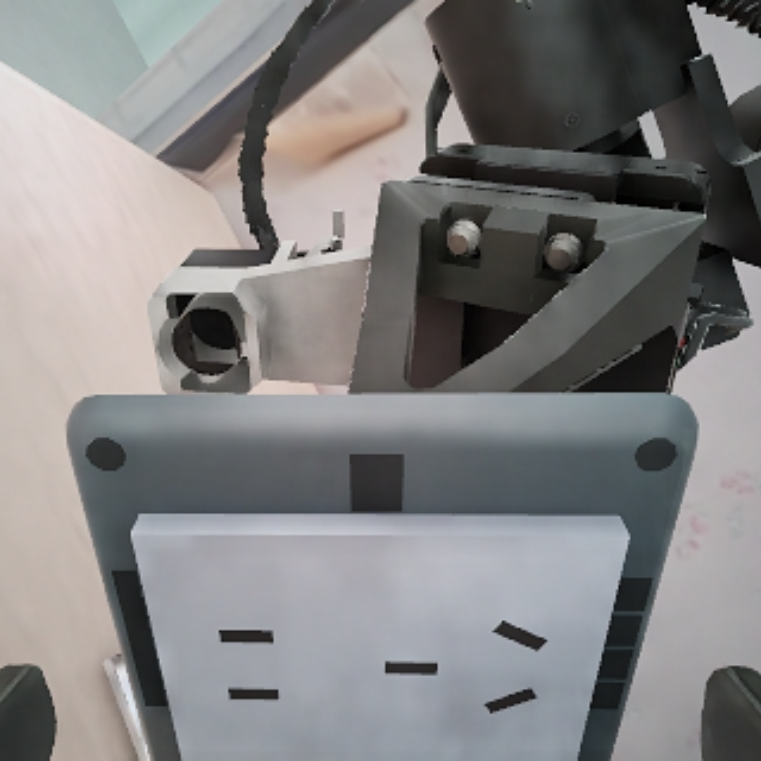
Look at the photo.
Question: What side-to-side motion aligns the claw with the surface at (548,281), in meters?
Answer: 0.035 right

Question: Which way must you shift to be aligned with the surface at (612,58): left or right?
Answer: right

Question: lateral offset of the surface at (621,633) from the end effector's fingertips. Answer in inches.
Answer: 1.4 right

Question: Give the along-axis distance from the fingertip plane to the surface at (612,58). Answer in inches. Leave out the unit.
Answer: 6.8

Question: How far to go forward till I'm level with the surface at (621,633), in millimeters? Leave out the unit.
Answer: 8

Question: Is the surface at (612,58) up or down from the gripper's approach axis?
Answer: up

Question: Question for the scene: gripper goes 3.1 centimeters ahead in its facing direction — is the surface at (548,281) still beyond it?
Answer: yes

